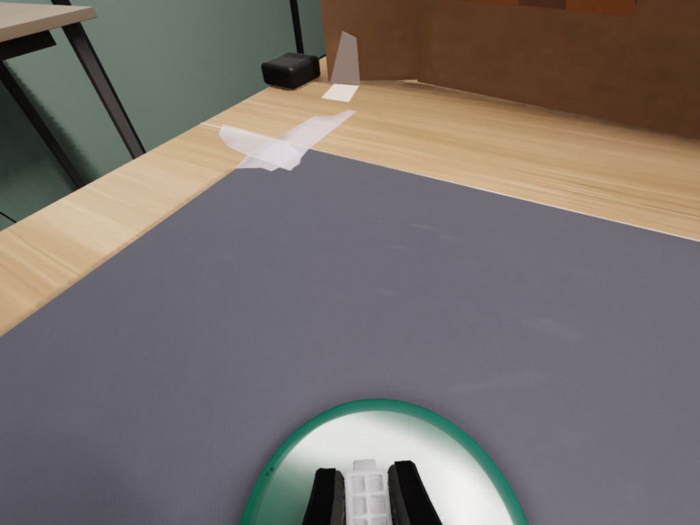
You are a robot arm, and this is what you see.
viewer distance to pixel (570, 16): 0.266 m.
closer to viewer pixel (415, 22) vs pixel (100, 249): Pixel (100, 249).
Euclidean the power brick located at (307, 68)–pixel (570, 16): 0.243 m.
